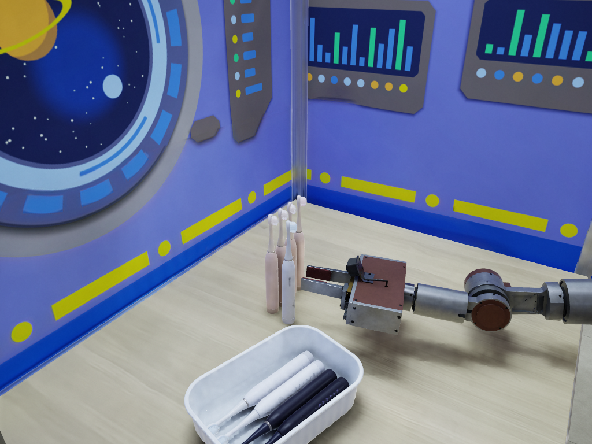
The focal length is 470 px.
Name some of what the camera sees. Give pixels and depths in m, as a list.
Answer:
- white electric toothbrush (289, 281): 0.841 m

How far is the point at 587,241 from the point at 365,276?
1.876ft

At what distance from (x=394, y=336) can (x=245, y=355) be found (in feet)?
0.942

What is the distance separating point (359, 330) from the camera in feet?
2.853

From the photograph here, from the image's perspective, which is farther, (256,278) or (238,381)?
(256,278)

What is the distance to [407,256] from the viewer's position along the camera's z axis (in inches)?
43.30

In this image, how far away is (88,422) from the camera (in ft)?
2.260

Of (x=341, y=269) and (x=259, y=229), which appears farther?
(x=259, y=229)

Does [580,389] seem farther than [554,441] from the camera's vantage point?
Yes

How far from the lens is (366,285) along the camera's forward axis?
2.540 feet

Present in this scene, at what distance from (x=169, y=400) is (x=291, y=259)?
297 millimetres

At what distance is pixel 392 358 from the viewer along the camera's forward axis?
0.807 meters

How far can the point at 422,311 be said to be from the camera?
76.7cm

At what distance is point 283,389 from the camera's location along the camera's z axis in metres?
0.705

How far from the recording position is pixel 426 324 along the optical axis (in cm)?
88.6

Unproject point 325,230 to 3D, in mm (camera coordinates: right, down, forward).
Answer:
(74, 23, 1210)

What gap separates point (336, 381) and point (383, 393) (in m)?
0.082

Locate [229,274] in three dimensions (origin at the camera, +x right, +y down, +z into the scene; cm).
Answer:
(-14.4, 11.5, 103.1)
